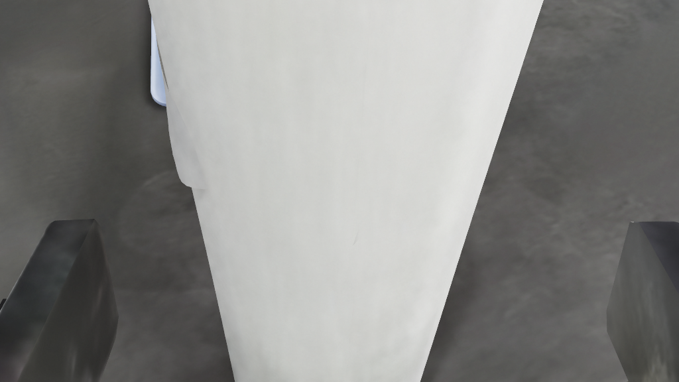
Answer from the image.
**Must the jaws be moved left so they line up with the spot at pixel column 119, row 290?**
Yes

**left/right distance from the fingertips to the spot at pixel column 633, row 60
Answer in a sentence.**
For the fingers to line up with the spot at pixel column 633, row 60, the hand should shift 12.2 centimetres to the right.

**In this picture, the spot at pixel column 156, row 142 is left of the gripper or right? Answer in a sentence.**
To bring the tool in line with the spot at pixel column 156, row 142, nudge it left.

